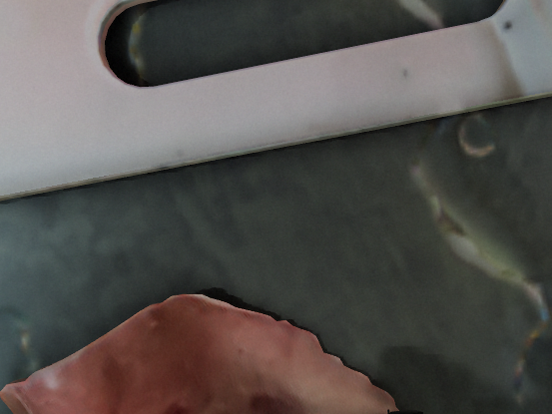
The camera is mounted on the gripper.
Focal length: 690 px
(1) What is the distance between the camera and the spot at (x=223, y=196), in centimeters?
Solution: 24.5
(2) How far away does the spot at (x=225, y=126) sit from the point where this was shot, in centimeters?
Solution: 23.4
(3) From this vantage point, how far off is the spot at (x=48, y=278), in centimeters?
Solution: 24.5
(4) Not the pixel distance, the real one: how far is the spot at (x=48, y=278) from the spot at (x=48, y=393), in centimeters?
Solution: 4.6
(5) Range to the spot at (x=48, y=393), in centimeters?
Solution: 21.4
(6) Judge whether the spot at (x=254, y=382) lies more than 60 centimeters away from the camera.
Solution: no
